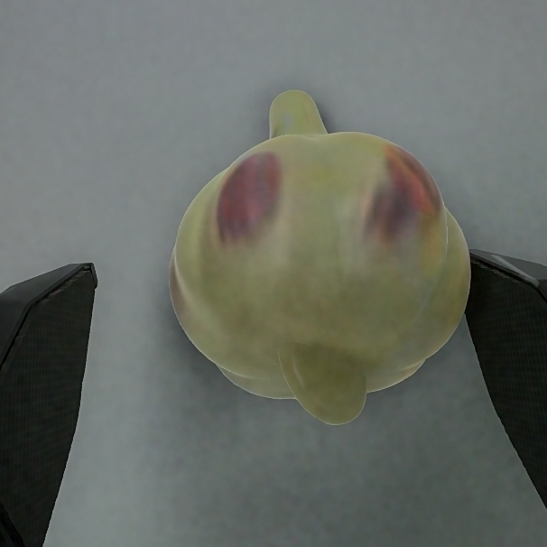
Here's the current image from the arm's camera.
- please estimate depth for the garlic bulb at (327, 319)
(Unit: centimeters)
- 9.0 centimeters, roughly.
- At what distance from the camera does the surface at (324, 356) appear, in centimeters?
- Its depth is about 9.6 centimeters.
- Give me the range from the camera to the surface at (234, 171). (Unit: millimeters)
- Depth: 94 millimeters.
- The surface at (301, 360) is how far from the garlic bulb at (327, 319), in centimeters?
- approx 0.9 centimeters
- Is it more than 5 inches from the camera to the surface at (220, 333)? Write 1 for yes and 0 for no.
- 0
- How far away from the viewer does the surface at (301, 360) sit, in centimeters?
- Around 9.3 centimeters.
